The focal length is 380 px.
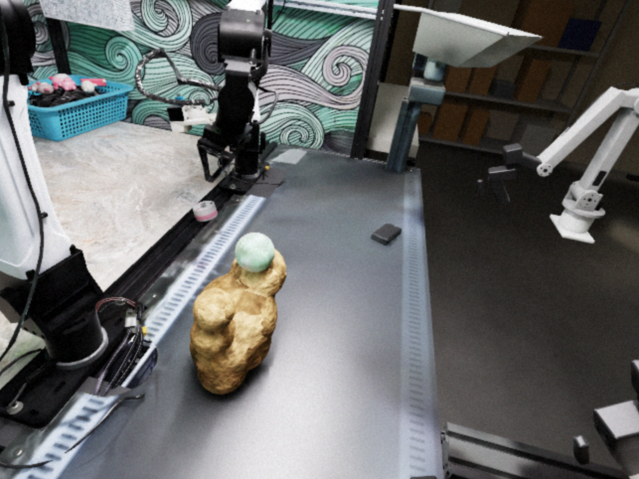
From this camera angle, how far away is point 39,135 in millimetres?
1026

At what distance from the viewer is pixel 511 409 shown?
141.1 centimetres

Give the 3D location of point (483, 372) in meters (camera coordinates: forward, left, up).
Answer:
(1.539, -0.649, -0.528)

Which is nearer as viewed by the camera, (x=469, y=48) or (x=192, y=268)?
(x=192, y=268)

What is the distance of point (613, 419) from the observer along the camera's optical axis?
0.350 meters

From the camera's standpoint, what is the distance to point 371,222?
875 millimetres

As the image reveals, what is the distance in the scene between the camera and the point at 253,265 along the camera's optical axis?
1.371 ft

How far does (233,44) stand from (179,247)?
1.222 ft

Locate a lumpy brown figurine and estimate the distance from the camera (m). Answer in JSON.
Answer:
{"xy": [224, 317], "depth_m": 0.373}

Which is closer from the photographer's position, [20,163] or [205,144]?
[20,163]

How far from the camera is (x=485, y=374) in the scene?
1.532m

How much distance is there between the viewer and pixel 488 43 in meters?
0.852

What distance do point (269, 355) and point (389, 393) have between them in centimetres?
16.7

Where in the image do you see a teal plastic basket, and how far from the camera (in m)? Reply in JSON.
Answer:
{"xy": [56, 135], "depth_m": 1.012}

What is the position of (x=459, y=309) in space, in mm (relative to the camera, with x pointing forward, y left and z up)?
(1839, -664, -334)

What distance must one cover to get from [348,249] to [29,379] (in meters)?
0.544

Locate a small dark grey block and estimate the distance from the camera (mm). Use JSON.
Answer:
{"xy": [385, 234], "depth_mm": 807}

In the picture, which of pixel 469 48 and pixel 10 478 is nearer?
pixel 10 478

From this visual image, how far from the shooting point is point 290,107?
3.929 feet

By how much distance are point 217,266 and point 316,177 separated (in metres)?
0.471
